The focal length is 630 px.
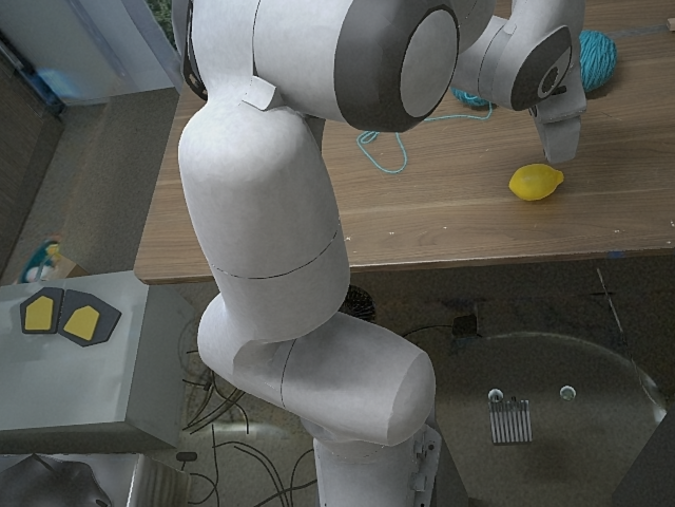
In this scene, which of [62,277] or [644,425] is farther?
[62,277]

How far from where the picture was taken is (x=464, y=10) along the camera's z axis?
1.665 feet

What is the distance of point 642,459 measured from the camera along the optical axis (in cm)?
116.5

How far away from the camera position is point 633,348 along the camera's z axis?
5.724 ft

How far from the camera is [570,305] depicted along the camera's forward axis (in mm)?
1852

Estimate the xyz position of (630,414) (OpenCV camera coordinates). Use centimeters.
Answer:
(78.4, 43.1, 166.1)

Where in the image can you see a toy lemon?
(523, 183)

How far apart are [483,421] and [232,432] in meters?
0.748

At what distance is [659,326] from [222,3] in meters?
1.702

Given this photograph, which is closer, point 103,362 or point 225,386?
point 103,362

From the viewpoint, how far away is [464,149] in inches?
45.37

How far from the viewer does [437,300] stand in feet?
6.464

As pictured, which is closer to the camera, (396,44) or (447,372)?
(396,44)

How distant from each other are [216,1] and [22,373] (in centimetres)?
172.3

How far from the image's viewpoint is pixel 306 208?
43.8 cm

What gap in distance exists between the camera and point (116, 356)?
1800mm

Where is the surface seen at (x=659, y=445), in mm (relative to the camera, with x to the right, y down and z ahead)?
(533, 317, 1024)

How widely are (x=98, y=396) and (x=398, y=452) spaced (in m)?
1.202
